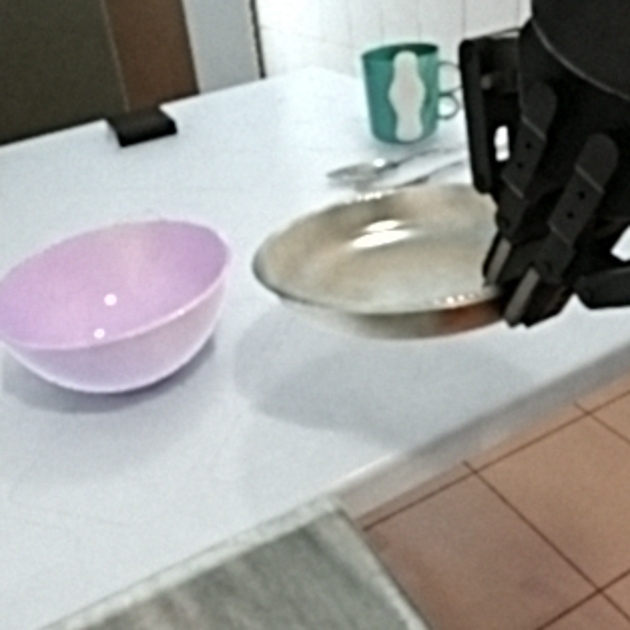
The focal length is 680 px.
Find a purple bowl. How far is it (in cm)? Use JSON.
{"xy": [167, 303], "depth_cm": 48.0}
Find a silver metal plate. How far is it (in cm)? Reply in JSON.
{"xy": [412, 243], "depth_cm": 40.8}
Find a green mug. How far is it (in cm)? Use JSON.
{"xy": [388, 89], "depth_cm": 70.0}
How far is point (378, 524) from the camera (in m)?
1.235
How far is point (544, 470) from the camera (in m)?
1.301
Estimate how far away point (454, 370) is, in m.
0.402
